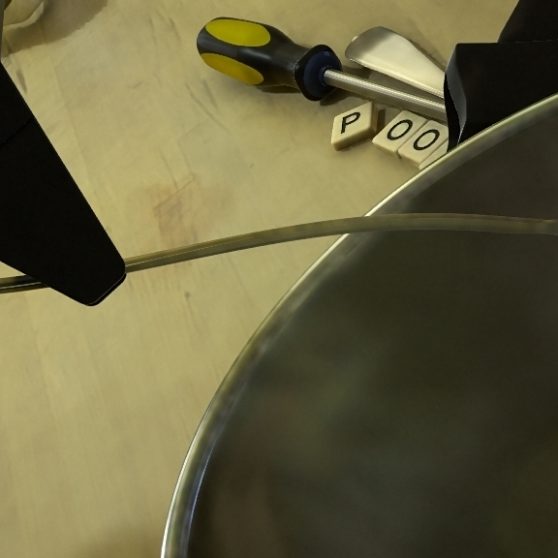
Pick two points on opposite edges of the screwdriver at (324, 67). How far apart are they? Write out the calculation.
Real span ≈ 2.3 cm
Edge pixels: (314, 101), (331, 49)
Span in pixels = √((331 − 314)² + (101 − 49)²) = 55 px
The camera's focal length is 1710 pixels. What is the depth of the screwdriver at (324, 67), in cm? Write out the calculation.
Depth = focal length × real span / span in pixels = 1710 × 2.3 / 55 = 71.5 cm
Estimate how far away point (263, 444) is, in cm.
43.1
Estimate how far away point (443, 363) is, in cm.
46.1
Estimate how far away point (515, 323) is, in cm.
46.2
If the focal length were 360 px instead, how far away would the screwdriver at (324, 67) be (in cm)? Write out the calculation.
Depth = focal length × real span / span in pixels = 360 × 2.3 / 55 = 15.1 cm
